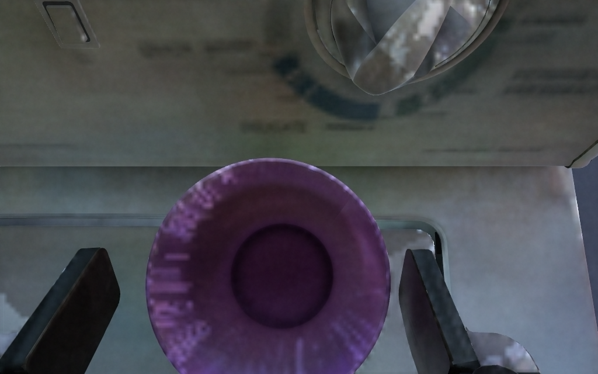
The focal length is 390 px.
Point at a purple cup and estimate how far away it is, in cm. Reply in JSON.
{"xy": [220, 290], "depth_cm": 18.2}
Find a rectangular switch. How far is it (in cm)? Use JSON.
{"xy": [75, 34], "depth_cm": 13.9}
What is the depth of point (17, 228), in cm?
22.6
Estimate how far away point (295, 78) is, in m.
0.16
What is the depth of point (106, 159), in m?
0.21
